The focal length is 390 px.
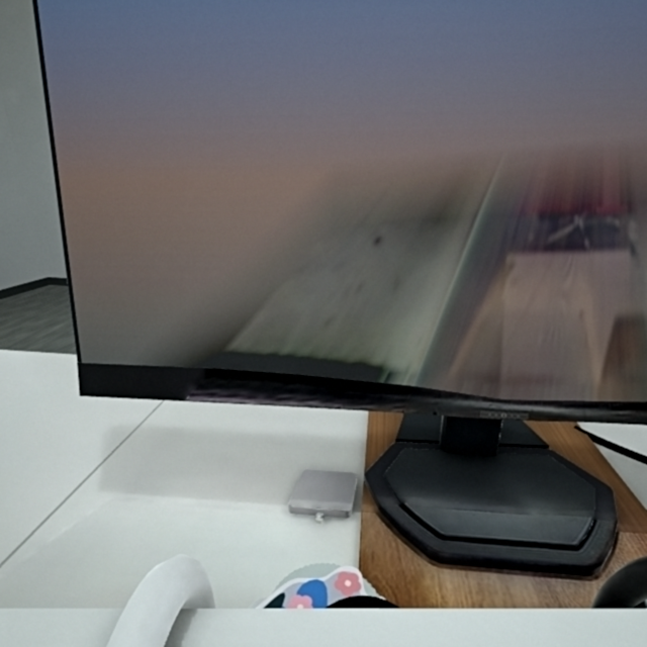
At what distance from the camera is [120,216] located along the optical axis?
0.987ft

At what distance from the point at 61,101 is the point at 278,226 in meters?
0.185

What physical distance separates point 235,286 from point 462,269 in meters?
0.172

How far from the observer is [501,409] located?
299 mm

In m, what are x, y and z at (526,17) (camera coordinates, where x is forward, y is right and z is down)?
(0.249, 0.130, -0.196)

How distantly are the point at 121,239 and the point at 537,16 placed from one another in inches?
12.85

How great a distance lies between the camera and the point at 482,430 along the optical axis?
14.93 inches

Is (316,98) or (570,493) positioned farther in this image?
(570,493)

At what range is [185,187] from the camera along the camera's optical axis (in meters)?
0.292

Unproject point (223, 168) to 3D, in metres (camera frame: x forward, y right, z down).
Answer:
(0.286, -0.073, -0.114)

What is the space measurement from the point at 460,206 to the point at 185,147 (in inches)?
8.03

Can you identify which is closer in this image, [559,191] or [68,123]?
[559,191]

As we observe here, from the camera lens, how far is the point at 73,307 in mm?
321

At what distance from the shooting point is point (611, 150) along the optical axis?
25.9 cm

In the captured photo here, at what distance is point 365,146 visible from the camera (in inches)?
10.77

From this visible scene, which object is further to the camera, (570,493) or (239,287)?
(570,493)

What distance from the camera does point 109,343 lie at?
0.324 meters
